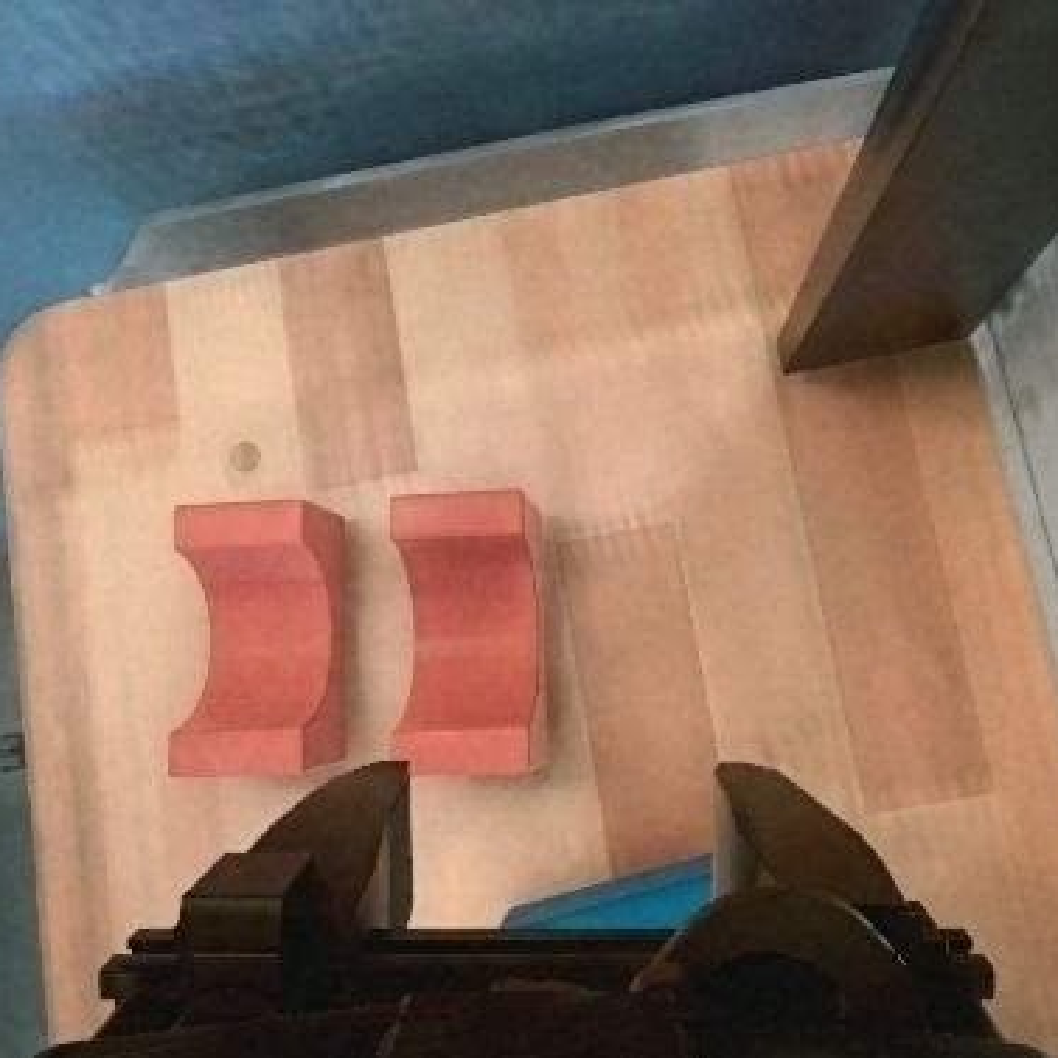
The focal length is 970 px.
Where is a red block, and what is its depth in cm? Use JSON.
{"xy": [296, 677], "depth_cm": 22.4}
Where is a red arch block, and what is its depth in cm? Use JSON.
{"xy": [484, 641], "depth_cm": 22.3}
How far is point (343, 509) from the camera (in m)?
0.242
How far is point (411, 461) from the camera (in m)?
0.243
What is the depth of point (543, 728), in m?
0.222
